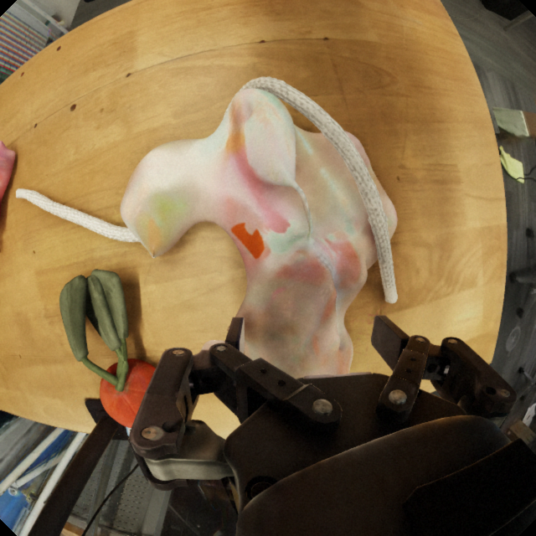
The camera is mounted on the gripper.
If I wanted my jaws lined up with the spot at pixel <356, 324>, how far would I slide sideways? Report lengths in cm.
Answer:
Close to 6.5 centimetres to the right.
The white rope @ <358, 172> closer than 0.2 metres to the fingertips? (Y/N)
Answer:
Y
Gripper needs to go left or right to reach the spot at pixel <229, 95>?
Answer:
Left, that's it.
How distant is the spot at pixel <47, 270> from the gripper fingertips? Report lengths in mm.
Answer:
300 millimetres in a straight line.
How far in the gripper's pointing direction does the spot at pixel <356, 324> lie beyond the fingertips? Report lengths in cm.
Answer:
Estimated 7.1 centimetres.
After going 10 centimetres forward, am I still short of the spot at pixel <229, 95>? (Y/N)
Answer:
N
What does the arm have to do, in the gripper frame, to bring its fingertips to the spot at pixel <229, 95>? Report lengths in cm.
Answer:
Move 6.2 centimetres to the left, 18.9 centimetres up and 7.1 centimetres forward.
